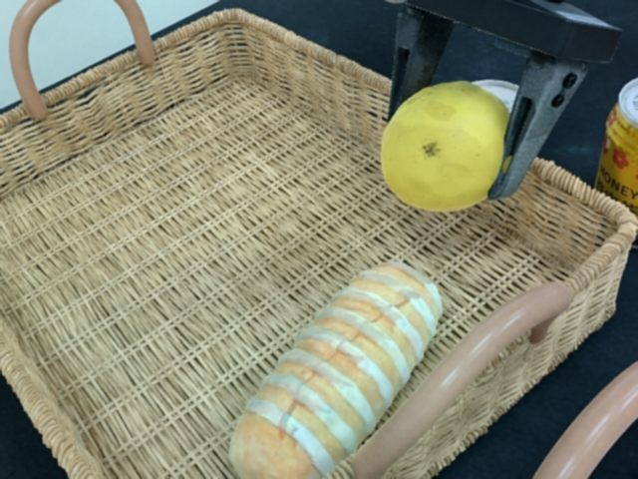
Next: the spot at [339, 39] or the spot at [522, 364], which is closer to the camera? Answer: the spot at [522, 364]
which one closer to camera, the spot at [572, 323] or the basket at [223, 234]? Answer: the spot at [572, 323]
Please tell me the depth of the striped long bread at [369, 338] as seen from the camera. (Unit: cm) Answer: 34.4 centimeters
Estimate depth: the spot at [294, 300]. (Unit: cm) Answer: 42.8 centimeters
